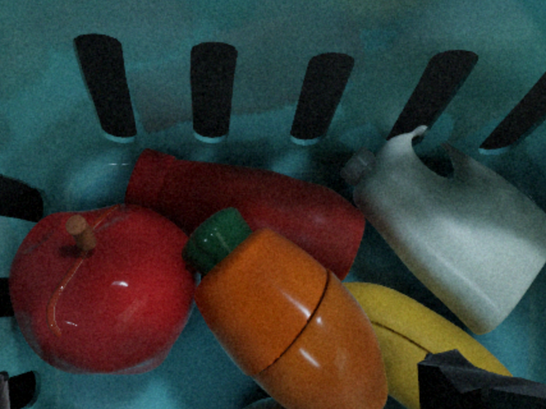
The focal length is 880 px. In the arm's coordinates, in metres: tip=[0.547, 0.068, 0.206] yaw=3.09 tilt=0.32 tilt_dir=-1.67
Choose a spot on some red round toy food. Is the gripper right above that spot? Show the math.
Red round toy food: at (67, 299)
Where the gripper would land: (207, 328)
Gap right in the image ≈ -0.041 m
Gap up in the image ≈ 0.013 m
Image right, in the arm's axes = (cos(yaw), sin(yaw)) = (cos(3.09), sin(3.09)) = (-0.999, 0.052)
Image up, in the arm's axes = (-sin(yaw), cos(yaw)) = (-0.052, -0.999)
Move = gap right * image right + gap up * image up = -0.041 * (-0.999, 0.052) + 0.013 * (-0.052, -0.999) = (0.040, -0.015) m
Target = tip + move = (0.547, 0.068) + (0.040, -0.015) = (0.587, 0.053) m
Distance to move = sqrt(0.040^2 + (-0.015)^2) = 0.043 m
Lined up (within 0.02 m)? 0.043 >= 0.02, so no
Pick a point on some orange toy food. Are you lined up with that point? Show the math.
Orange toy food: at (317, 352)
Where the gripper would land: (207, 328)
Gap right in the image ≈ 0.032 m
Gap up in the image ≈ -0.002 m
Image right, in the arm's axes = (cos(yaw), sin(yaw)) = (cos(3.09), sin(3.09)) = (-0.999, 0.052)
Image up, in the arm's axes = (-sin(yaw), cos(yaw)) = (-0.052, -0.999)
Move = gap right * image right + gap up * image up = 0.032 * (-0.999, 0.052) + (-0.002) * (-0.052, -0.999) = (-0.032, 0.004) m
Target = tip + move = (0.547, 0.068) + (-0.032, 0.004) = (0.515, 0.072) m
Distance to move = sqrt((-0.032)^2 + 0.004^2) = 0.032 m
Lined up (within 0.02 m)? 0.032 >= 0.02, so no
